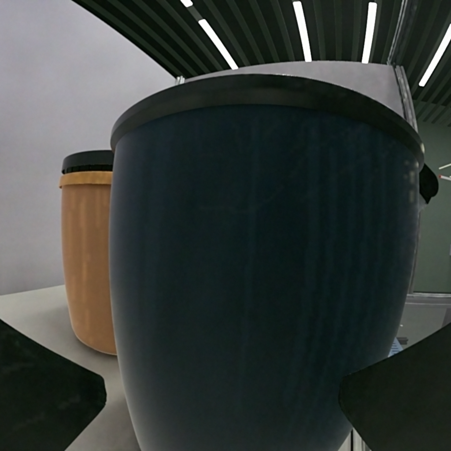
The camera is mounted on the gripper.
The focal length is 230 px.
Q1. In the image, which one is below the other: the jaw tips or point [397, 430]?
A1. point [397, 430]

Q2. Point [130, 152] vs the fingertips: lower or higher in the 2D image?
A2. higher

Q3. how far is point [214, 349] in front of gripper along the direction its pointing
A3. approximately 10 mm

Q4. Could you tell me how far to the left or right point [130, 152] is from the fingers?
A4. 40 mm to the left

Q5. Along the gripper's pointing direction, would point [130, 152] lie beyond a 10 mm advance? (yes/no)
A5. yes

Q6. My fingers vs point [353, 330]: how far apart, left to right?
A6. 50 mm to the right

